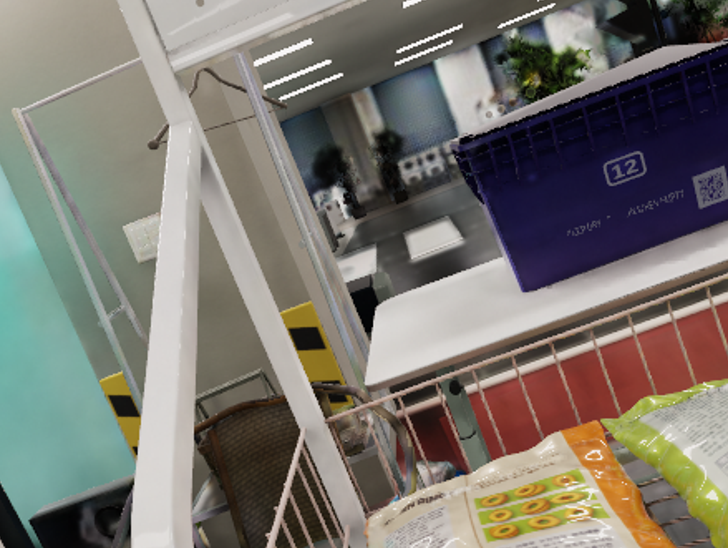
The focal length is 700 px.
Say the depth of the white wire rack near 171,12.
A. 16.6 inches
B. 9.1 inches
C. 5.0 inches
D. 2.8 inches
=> A. 16.6 inches
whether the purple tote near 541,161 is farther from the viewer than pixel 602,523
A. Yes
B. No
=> A. Yes
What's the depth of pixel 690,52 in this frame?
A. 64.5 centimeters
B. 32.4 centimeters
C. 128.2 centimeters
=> C. 128.2 centimeters
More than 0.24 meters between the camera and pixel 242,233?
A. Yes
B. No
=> A. Yes
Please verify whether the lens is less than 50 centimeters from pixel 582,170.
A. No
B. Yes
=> A. No
